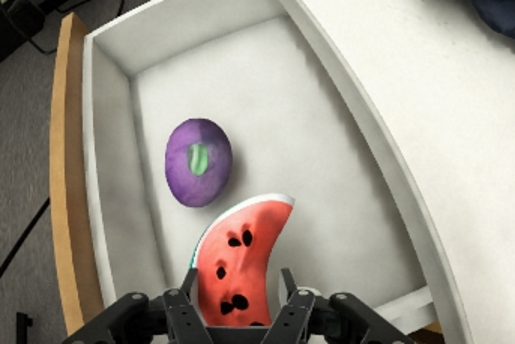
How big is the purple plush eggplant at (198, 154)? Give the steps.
True size: about 8.0 cm
Endpoints: (198, 119), (198, 206)
Apparent size = 206 - 119 = 87 px
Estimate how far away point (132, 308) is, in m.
0.135
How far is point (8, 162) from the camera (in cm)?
145.8
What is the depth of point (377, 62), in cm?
14.3
